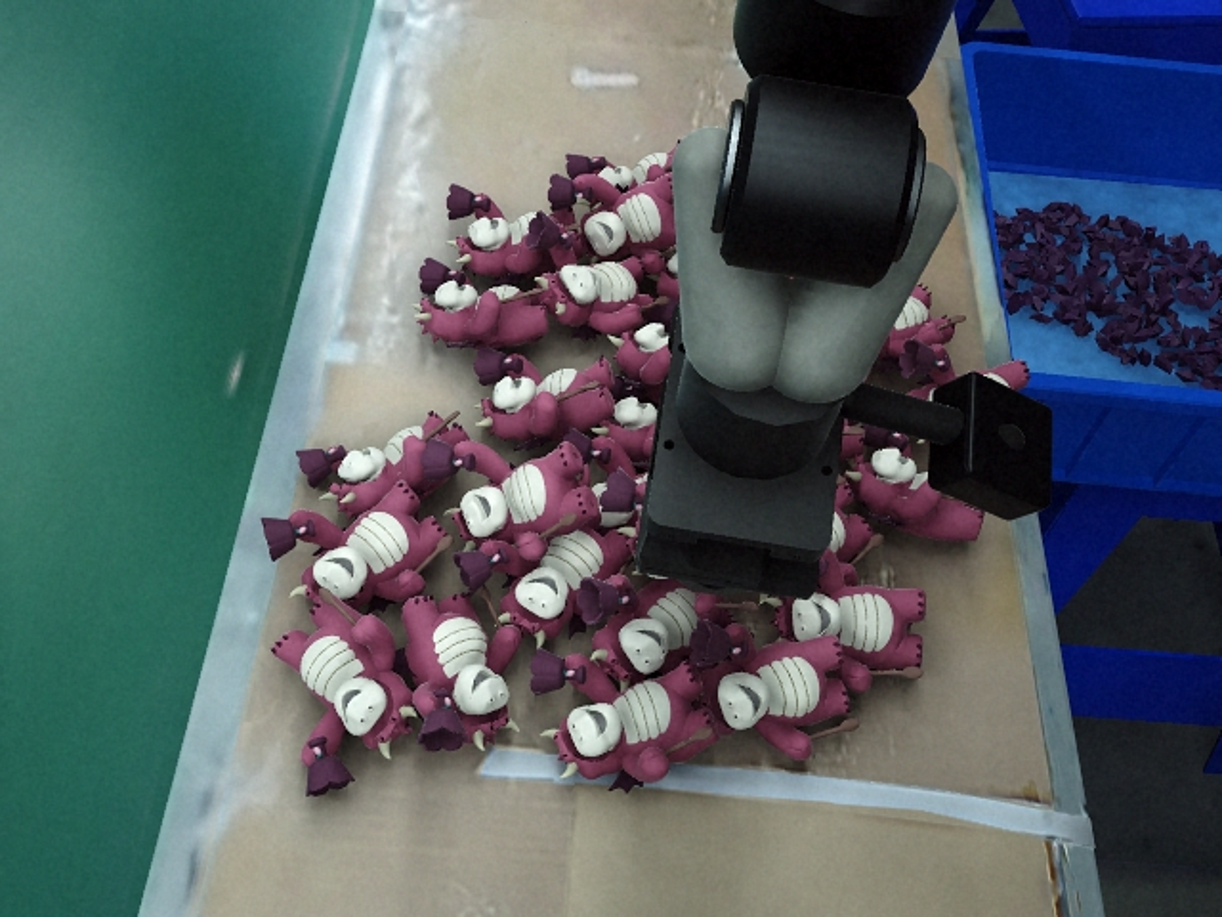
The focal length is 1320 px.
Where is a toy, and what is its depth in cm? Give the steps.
Pixel: (594, 738)
Edge pixels: (563, 718), (719, 732)
Size in the image = √((719 - 563)² + (732 - 718)²) = 157 px
True size ≈ 7.4 cm
Distance = focal length · true size / size in the image = 1320 · 7.4 / 157 = 62.2 cm
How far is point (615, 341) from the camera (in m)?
0.758
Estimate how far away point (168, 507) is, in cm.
71.2
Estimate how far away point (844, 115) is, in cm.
37.7
